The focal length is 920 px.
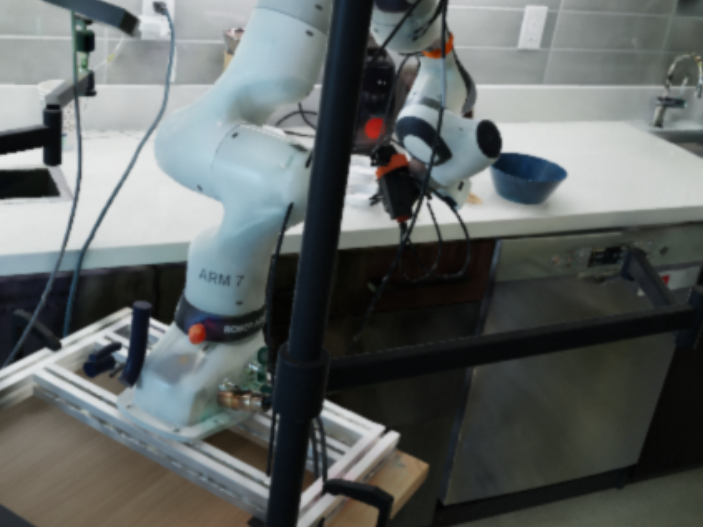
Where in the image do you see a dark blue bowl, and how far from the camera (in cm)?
[509,182], 195.6 cm

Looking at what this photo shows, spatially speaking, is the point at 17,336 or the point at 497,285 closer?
the point at 17,336

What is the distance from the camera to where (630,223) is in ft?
6.796

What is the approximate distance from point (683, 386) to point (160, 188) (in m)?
1.476

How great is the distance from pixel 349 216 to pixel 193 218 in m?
0.307

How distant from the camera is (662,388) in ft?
7.899

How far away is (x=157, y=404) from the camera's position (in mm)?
1213

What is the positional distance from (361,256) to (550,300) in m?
0.507

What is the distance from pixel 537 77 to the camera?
2540mm

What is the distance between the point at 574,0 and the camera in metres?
2.477

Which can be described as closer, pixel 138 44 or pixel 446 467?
pixel 138 44

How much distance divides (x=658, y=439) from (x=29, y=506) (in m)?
1.854

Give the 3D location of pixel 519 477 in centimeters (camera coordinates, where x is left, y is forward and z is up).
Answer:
(-40.9, 228.6, -52.3)

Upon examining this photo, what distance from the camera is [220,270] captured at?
1.199m

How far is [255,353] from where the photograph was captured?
1265mm

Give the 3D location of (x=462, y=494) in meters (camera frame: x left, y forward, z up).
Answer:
(-0.265, 2.229, -0.551)

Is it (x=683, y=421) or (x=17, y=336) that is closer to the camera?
(x=17, y=336)

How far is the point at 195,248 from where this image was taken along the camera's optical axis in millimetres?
1213
